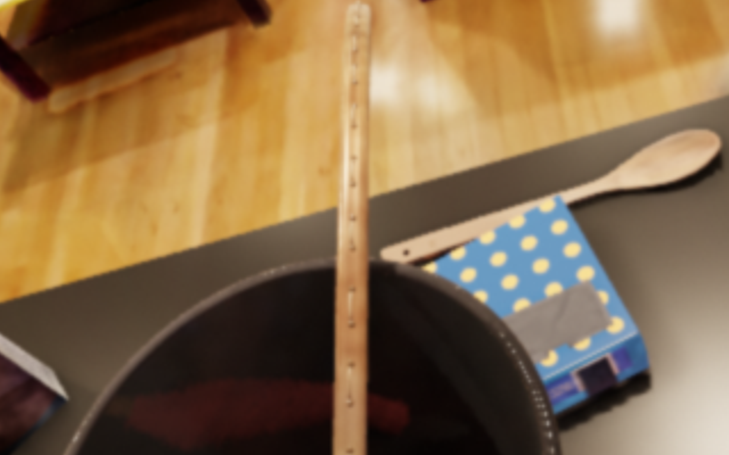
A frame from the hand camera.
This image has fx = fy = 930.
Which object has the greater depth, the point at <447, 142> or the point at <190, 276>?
The point at <447, 142> is deeper.
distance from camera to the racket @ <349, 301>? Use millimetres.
I'd say 218 mm.
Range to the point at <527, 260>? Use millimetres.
Maybe 753 mm.
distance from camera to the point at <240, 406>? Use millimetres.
The depth is 577 mm.
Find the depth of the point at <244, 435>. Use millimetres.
Depth: 588 mm.
